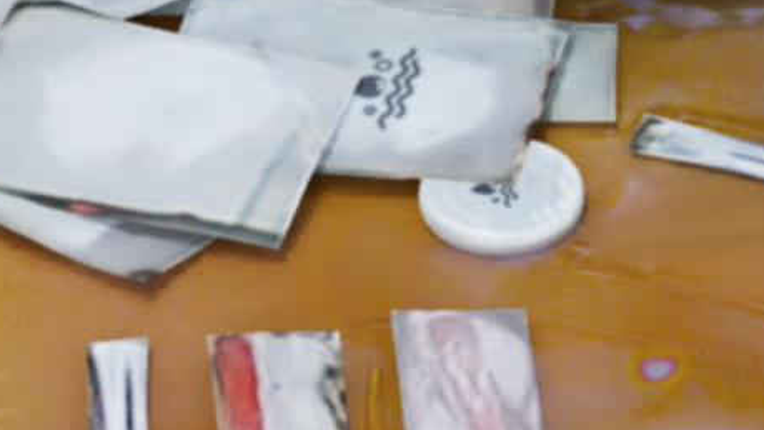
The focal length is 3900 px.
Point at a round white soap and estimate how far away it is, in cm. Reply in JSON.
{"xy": [533, 222], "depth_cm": 101.6}
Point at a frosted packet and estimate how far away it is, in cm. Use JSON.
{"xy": [59, 115], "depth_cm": 106.3}
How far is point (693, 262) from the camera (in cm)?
101.0
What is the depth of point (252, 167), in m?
1.040
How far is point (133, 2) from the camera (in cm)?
110.3
